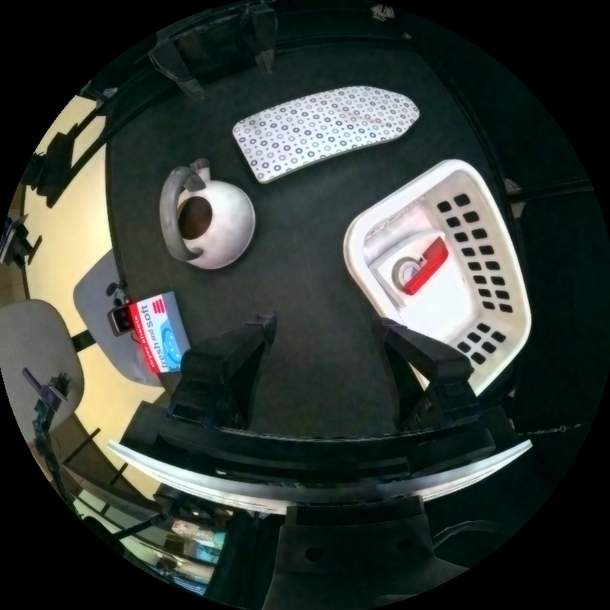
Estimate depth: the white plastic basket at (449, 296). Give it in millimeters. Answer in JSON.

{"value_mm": 288}

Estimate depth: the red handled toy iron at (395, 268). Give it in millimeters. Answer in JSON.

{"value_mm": 256}

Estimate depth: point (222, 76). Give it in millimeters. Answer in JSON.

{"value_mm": 214}

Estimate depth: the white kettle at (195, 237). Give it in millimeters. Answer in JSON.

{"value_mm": 276}

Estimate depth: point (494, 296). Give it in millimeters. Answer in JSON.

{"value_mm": 236}

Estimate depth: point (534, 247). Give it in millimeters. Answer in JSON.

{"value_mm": 227}

